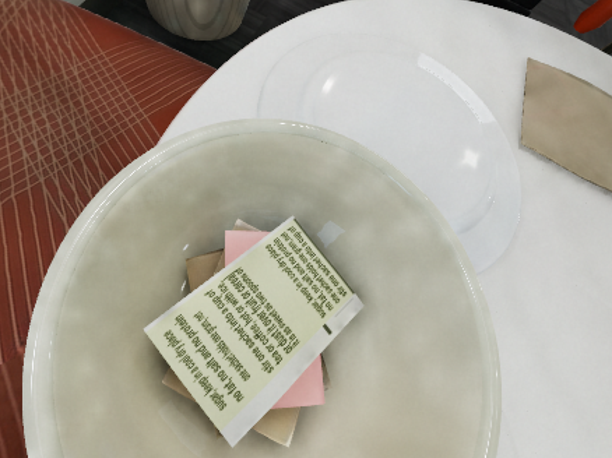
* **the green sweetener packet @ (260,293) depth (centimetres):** 11
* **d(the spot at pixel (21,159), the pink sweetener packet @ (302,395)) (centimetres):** 47
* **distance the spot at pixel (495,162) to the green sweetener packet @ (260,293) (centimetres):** 19
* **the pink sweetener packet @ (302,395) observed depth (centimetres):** 11
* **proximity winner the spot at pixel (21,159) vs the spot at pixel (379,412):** spot at pixel (379,412)
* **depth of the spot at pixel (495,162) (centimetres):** 22
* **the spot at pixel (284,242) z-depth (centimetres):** 13
